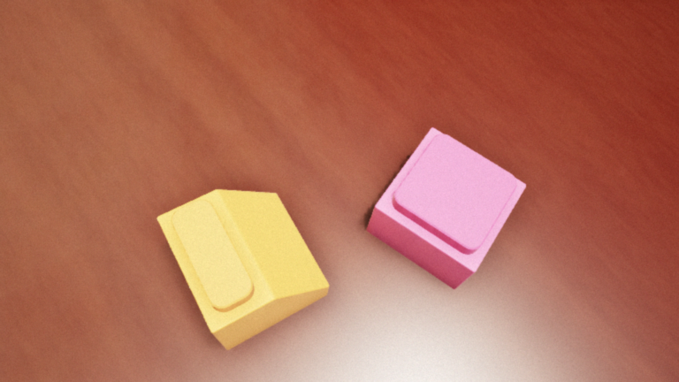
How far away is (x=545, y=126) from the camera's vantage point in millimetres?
180

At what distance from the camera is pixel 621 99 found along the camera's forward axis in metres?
0.188

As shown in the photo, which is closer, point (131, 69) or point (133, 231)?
point (133, 231)

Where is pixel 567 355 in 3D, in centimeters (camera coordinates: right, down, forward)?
(6.5, 4.7, 14.9)

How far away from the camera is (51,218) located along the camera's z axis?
15.4 cm

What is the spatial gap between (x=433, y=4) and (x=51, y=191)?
14.7cm

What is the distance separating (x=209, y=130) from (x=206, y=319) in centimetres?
7.2

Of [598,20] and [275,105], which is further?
[598,20]

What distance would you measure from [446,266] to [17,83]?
149 millimetres

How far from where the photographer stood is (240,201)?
5.32 inches

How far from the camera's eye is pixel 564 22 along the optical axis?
0.658ft

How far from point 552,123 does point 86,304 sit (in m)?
0.158

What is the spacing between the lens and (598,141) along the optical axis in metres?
0.180

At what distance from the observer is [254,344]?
0.471ft

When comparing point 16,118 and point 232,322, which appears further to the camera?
point 16,118

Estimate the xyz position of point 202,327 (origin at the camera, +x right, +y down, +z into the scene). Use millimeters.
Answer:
(-38, 38, 144)

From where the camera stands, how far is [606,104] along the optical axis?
18.6 cm
